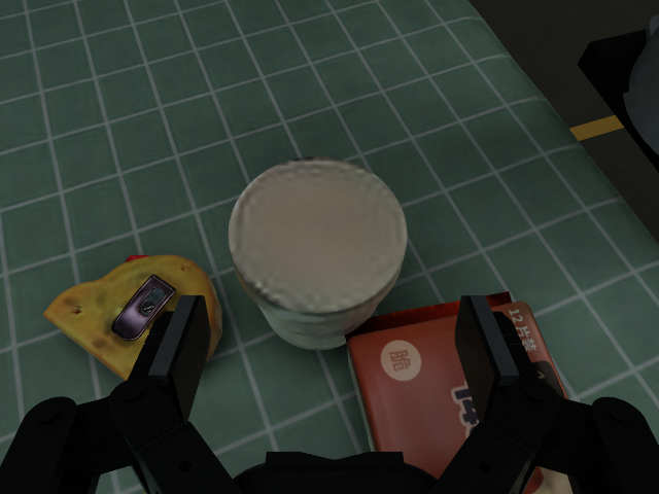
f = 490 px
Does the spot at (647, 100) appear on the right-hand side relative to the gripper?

Yes

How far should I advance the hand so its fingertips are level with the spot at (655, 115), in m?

Approx. 0.174 meters

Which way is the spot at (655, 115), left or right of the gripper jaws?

Right

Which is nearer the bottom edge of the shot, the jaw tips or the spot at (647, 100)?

The jaw tips

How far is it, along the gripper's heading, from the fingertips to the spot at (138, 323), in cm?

Approx. 4.7 centimeters

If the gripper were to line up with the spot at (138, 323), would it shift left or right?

Left

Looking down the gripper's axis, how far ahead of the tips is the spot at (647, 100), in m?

Approx. 0.184 meters

